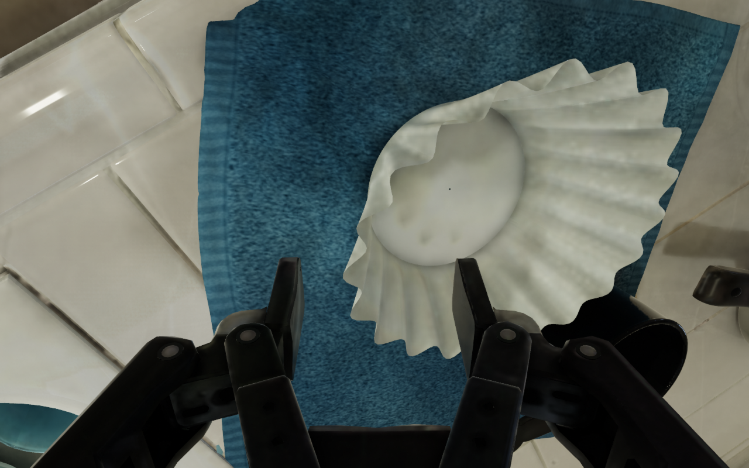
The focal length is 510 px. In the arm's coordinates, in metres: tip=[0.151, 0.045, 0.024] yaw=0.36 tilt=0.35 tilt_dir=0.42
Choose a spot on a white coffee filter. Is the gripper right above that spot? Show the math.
White coffee filter: pixel (580, 178)
Going straight down, the gripper lands at: (361, 252)
Error right in the image ≈ 0.118 m
Error up in the image ≈ 0.008 m
Image right, in the arm's axes = (cos(yaw), sin(yaw)) = (cos(0.36), sin(0.36)) = (0.936, 0.352)
Image up, in the arm's axes = (-sin(yaw), cos(yaw)) = (-0.352, 0.936)
Move = error right · image right + error up · image up = 0.118 · (0.936, 0.352) + 0.008 · (-0.352, 0.936) = (0.108, 0.049) m
Target = tip + move = (0.151, 0.045) + (0.108, 0.049) = (0.259, 0.094) m
Length of the move = √(0.108² + 0.049²) = 0.119 m
Lined up (within 0.02 m)? 0.119 ≥ 0.02, so no
